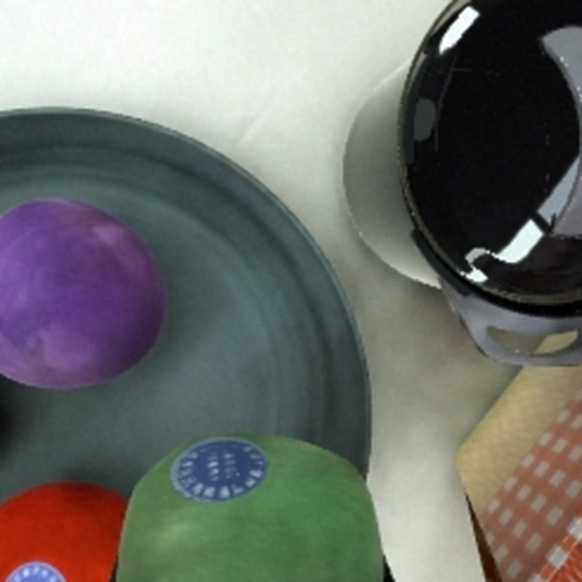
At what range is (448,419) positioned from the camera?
283 mm

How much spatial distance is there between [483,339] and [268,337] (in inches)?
3.64

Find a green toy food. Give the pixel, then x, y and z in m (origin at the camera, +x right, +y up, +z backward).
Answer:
(242, 538), at (-0.010, -0.044, -0.107)

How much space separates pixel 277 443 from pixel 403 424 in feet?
0.52

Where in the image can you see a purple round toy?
(29, 304)

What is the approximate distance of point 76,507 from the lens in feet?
0.64

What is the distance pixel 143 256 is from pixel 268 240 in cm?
7.2

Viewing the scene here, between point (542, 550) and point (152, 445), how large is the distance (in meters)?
0.15

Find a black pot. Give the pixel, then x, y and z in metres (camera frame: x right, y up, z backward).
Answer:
(365,180), at (0.028, 0.044, -0.216)

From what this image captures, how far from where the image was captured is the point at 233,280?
0.806ft

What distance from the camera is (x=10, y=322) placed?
0.16 meters

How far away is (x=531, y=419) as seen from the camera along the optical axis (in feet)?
0.80

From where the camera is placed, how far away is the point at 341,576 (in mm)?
109

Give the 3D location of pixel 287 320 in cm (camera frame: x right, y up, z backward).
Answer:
(-0.4, -1.2, -25.2)

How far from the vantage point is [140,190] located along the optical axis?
0.762 ft

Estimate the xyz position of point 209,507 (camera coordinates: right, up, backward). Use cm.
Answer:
(-1.7, -4.1, -11.1)

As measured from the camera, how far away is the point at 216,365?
0.819 feet
